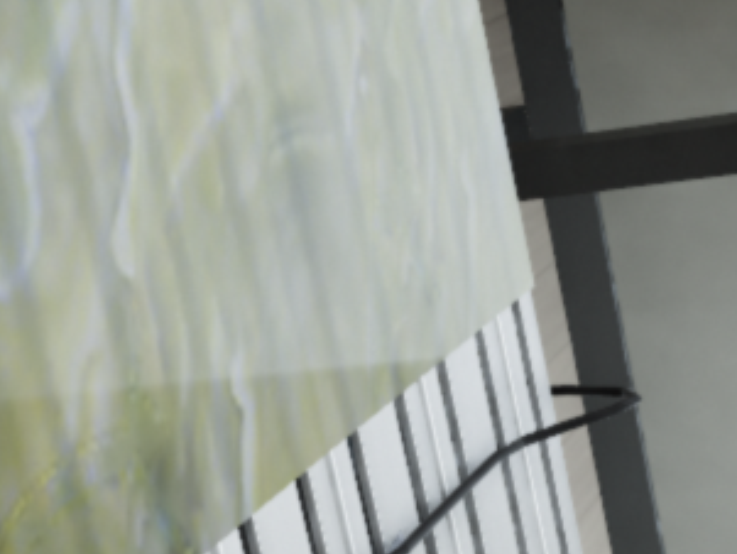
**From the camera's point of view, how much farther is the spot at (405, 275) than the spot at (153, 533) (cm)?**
Around 16.9 centimeters

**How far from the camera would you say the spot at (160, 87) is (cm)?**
Around 61.2 centimeters

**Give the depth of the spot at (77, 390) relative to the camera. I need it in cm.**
Around 55.7 centimeters

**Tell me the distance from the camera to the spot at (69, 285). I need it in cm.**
Around 56.0 centimeters

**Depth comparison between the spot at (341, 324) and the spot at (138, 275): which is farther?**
The spot at (341, 324)

